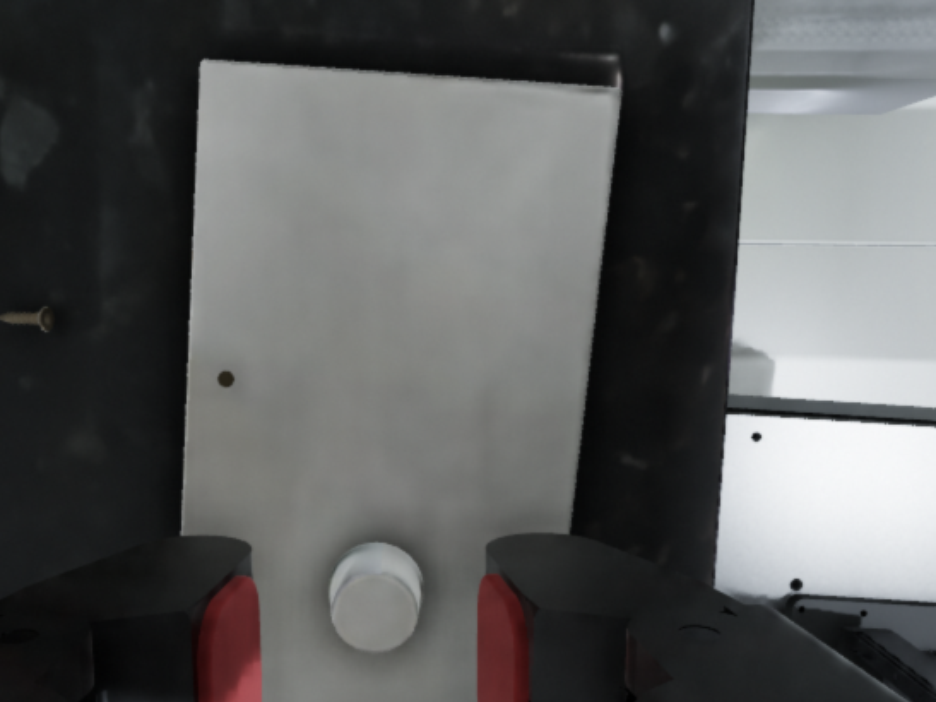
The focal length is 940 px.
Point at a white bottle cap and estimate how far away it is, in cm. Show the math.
Pixel: (365, 598)
Endpoints: (376, 543), (376, 652)
Span in the image = 652 − 543 = 109 px
Real span ≈ 2.7 cm
Distance = focal length × real span / span in the image = 940 × 2.7 / 109 = 23.3 cm
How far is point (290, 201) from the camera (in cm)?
22.5
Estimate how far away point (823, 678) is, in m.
0.125
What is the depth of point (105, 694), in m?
0.155
